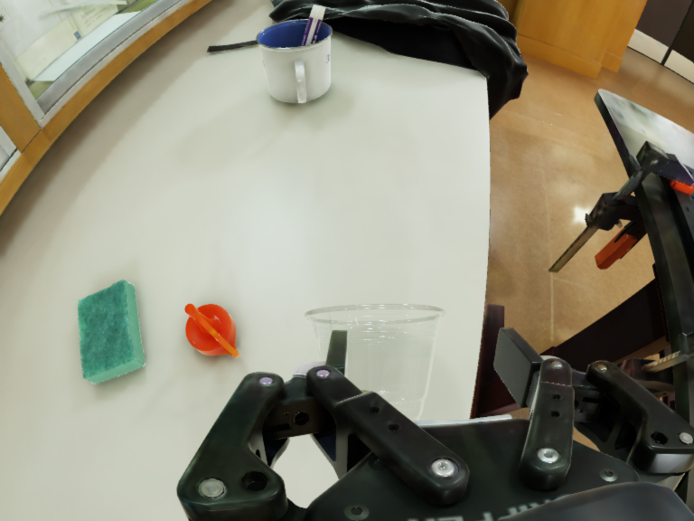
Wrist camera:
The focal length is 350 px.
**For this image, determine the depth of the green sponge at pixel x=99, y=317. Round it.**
10 inches or so.

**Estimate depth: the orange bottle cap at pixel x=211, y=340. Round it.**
Somewhere near 10 inches.

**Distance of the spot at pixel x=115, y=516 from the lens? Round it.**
I'd say 8 inches.

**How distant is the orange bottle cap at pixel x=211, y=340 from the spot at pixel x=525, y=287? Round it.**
About 45 inches apart.

